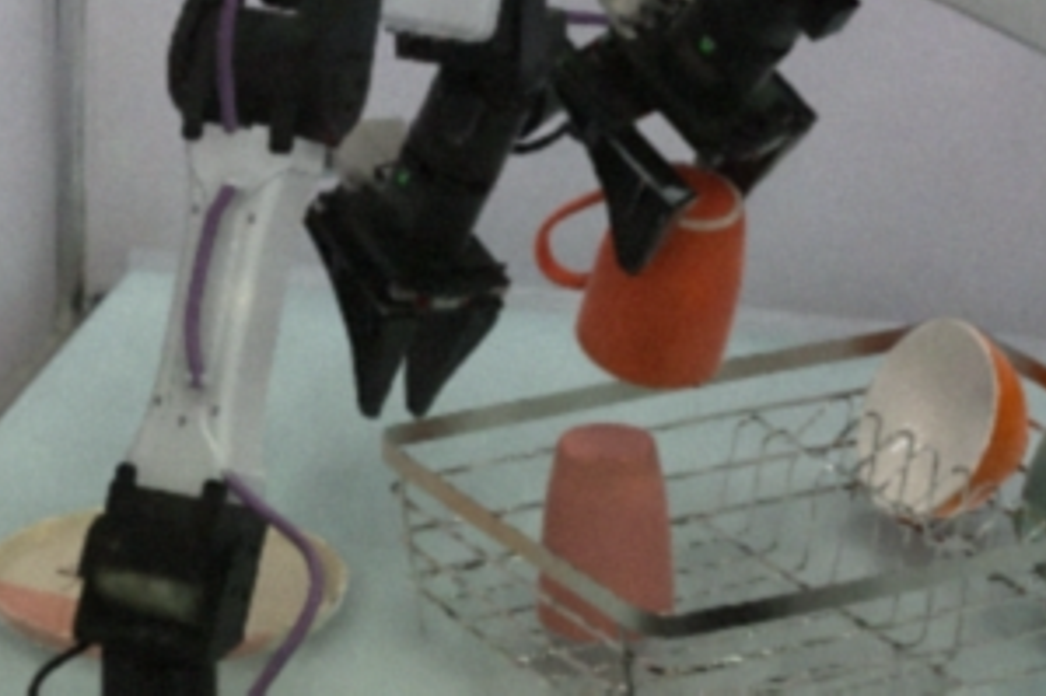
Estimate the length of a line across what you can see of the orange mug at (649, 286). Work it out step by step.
Real size ≈ 10.0 cm
Edge pixels: (578, 314), (744, 250)
Size in the image = √((744 − 578)² + (314 − 250)²) = 178 px
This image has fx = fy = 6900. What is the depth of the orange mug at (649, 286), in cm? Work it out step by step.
Distance from the camera = focal length × real size / size in the image = 6900 × 10.0 / 178 = 387.6 cm
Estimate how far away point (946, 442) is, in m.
4.021
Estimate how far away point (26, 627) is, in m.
3.874
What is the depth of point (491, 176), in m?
3.909
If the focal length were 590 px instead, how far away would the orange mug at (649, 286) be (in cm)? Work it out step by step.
Distance from the camera = focal length × real size / size in the image = 590 × 10.0 / 178 = 33.1 cm
